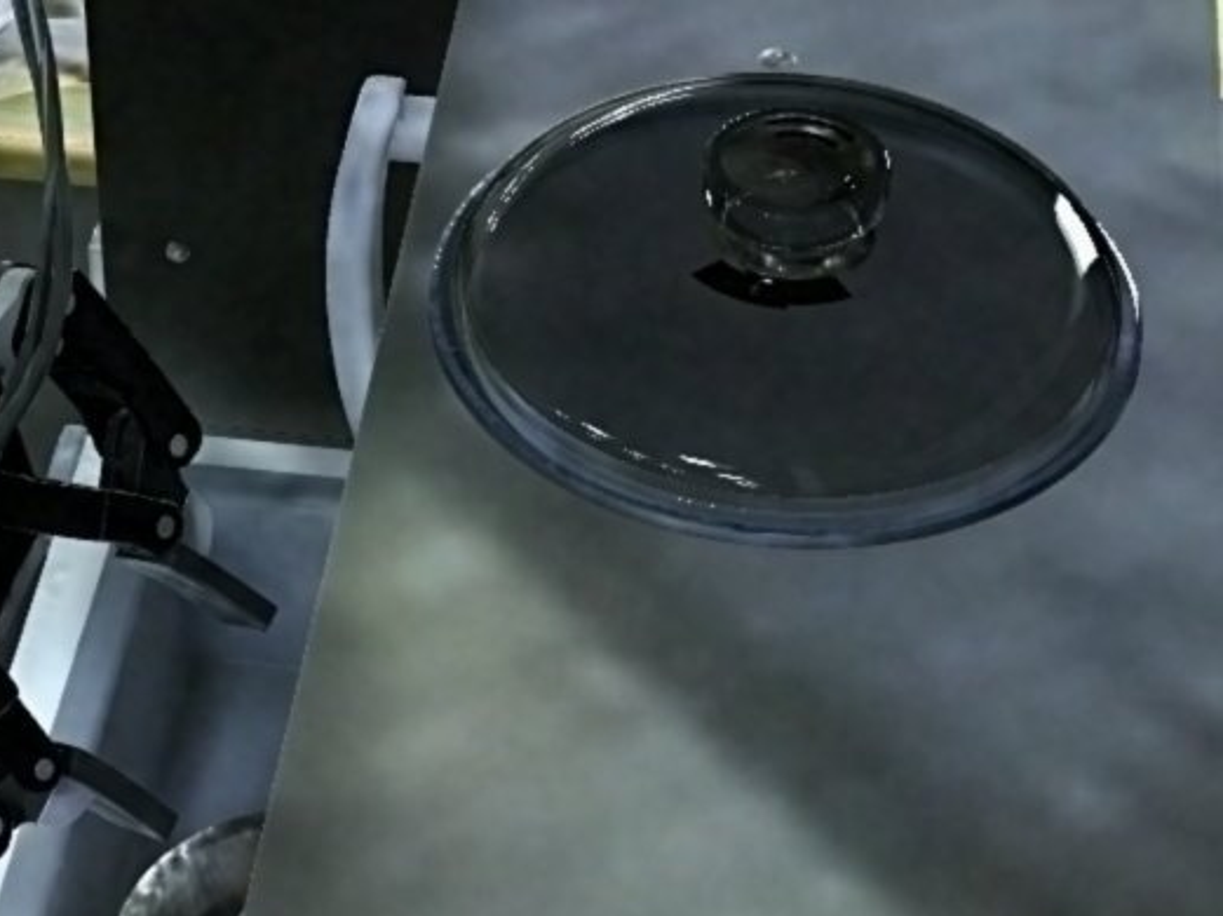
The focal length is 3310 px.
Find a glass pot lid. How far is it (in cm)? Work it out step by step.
Location: (754, 308)
Opposite edges: (429, 311), (1140, 311)
Apparent span = 1140 - 429 = 711 px
True span ≈ 12.1 cm
Depth = focal length · true span / apparent span = 3310 · 12.1 / 711 = 56.3 cm
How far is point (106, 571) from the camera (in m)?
1.07
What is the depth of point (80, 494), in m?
0.74
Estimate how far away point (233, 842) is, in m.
1.05
